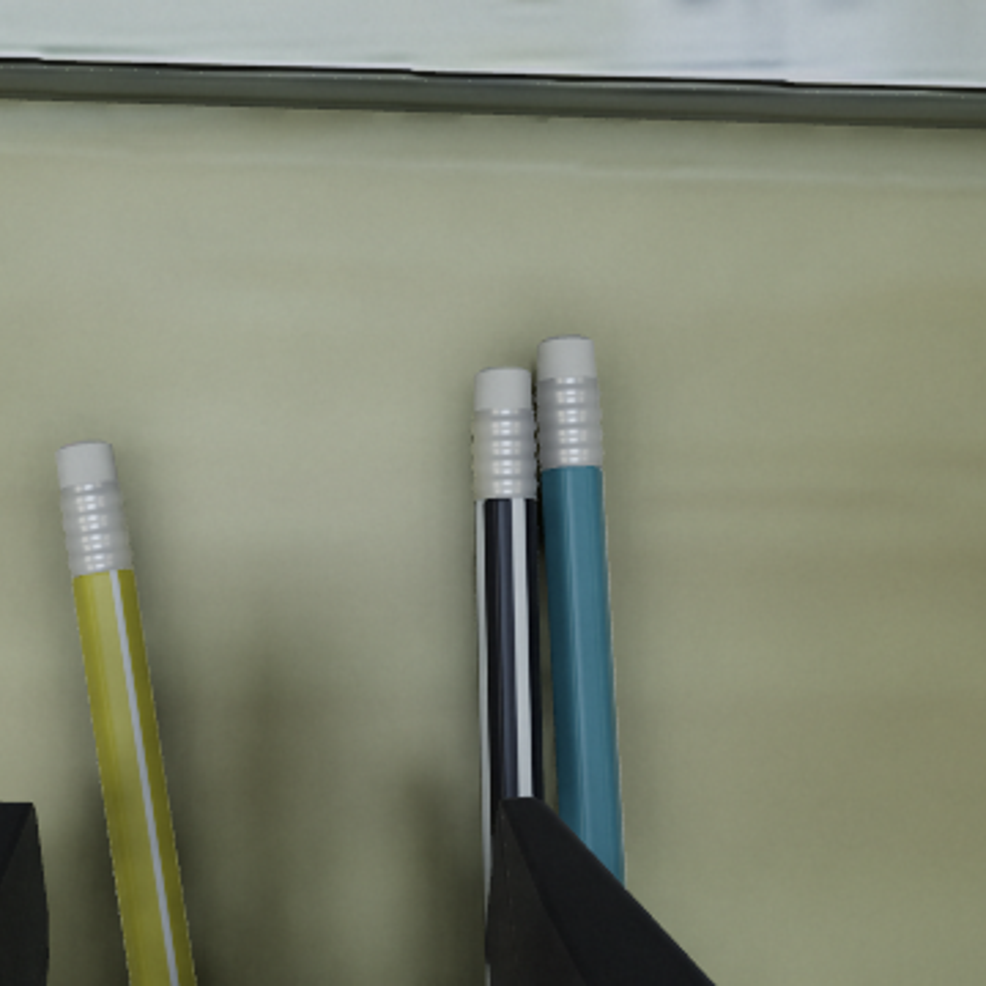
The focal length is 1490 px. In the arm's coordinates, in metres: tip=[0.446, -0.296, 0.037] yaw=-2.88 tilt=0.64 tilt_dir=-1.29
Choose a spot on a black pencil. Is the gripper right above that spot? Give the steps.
Black pencil: at (519, 749)
Spot straight below the gripper: (278, 782)
Gap right in the picture ≈ 0.027 m
Gap up in the picture ≈ 0.004 m
Picture right, in the arm's axes = (cos(yaw), sin(yaw)) = (cos(-2.88), sin(-2.88)) = (-0.966, -0.259)
Picture up, in the arm's axes = (-sin(yaw), cos(yaw)) = (0.259, -0.966)
Move = gap right · picture right + gap up · picture up = 0.027 · (-0.966, -0.259) + 0.004 · (0.259, -0.966) = (-0.025, -0.011) m
Target = tip + move = (0.446, -0.296) + (-0.025, -0.011) = (0.421, -0.307) m
Length of the move = √((-0.025)² + (-0.011)²) = 0.027 m
Lined up (within 0.02 m)? 0.027 ≥ 0.02, so no
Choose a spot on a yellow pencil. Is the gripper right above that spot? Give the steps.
Yellow pencil: at (105, 532)
Spot straight below the gripper: (278, 782)
Gap right in the picture ≈ -0.018 m
Gap up in the picture ≈ 0.029 m
Picture right, in the arm's axes = (cos(yaw), sin(yaw)) = (cos(-2.88), sin(-2.88)) = (-0.966, -0.259)
Picture up, in the arm's axes = (-sin(yaw), cos(yaw)) = (0.259, -0.966)
Move = gap right · picture right + gap up · picture up = -0.018 · (-0.966, -0.259) + 0.029 · (0.259, -0.966) = (0.025, -0.023) m
Target = tip + move = (0.446, -0.296) + (0.025, -0.023) = (0.471, -0.319) m
Length of the move = √(0.025² + (-0.023)²) = 0.034 m
Lined up (within 0.02 m)? 0.034 ≥ 0.02, so no
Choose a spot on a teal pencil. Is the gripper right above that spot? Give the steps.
Teal pencil: at (587, 798)
Spot straight below the gripper: (278, 782)
Gap right in the picture ≈ 0.035 m
Gap up in the picture ≈ -0.002 m
Picture right, in the arm's axes = (cos(yaw), sin(yaw)) = (cos(-2.88), sin(-2.88)) = (-0.966, -0.259)
Picture up, in the arm's axes = (-sin(yaw), cos(yaw)) = (0.259, -0.966)
Move = gap right · picture right + gap up · picture up = 0.035 · (-0.966, -0.259) + (-0.002) · (0.259, -0.966) = (-0.034, -0.007) m
Target = tip + move = (0.446, -0.296) + (-0.034, -0.007) = (0.412, -0.303) m
Length of the move = √((-0.034)² + (-0.007)²) = 0.035 m
Lined up (within 0.02 m)? 0.035 ≥ 0.02, so no
